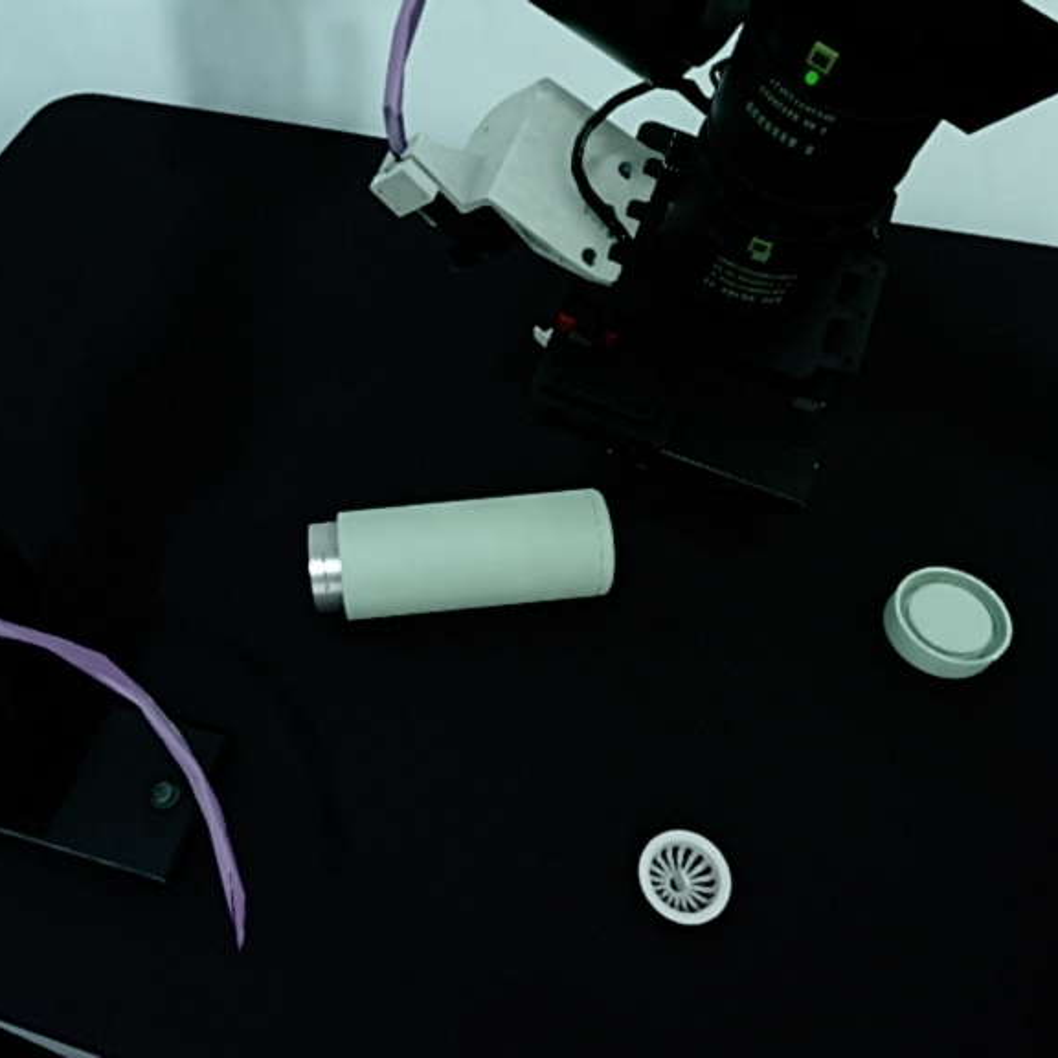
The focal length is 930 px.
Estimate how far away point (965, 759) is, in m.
0.484
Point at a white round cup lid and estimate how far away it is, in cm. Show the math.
Pixel: (957, 623)
Edges: (907, 662), (985, 584)
Span in pixels = sqrt((985 - 907)^2 + (662 - 584)^2) = 110 px
True span: about 6.4 cm
Depth = focal length * true span / span in pixels = 930 * 6.4 / 110 = 54.1 cm
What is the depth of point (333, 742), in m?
0.495
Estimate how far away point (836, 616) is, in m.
0.533
